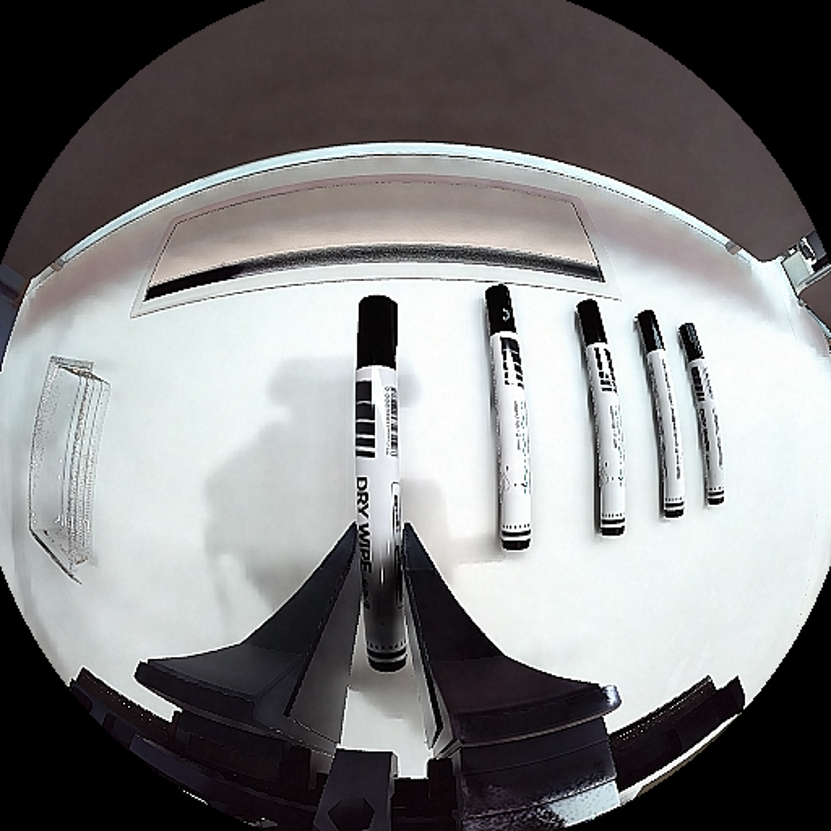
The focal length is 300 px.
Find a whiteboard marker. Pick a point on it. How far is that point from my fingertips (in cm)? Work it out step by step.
Where the fingertips would meet: pixel (380, 537), depth ~ 10.3 cm
Whiteboard marker: pixel (374, 395), depth ~ 10.2 cm
Forward = object depth - fingertip depth = 10.2 - 10.3 = -0.1 cm
Right of the fingertips ~ -0.2 cm
Down from the fingertips ~ -5.1 cm
Total distance = sqrt(forward**2 + right**2 + down**2) = sqrt((-0.1)**2 + (-0.2)**2 + (-5.1)**2) = 5.1 cm
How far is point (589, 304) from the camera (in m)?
0.160
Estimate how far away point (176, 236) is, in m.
0.183
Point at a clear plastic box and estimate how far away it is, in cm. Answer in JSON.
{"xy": [73, 409], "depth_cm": 14.7}
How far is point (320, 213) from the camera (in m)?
0.185
